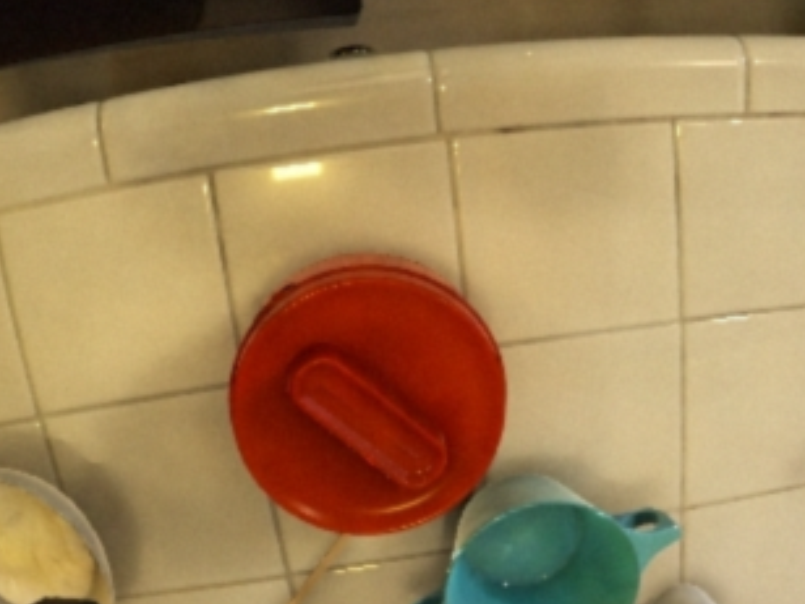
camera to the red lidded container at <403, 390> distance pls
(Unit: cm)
36 cm
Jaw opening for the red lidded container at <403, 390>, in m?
0.12 m
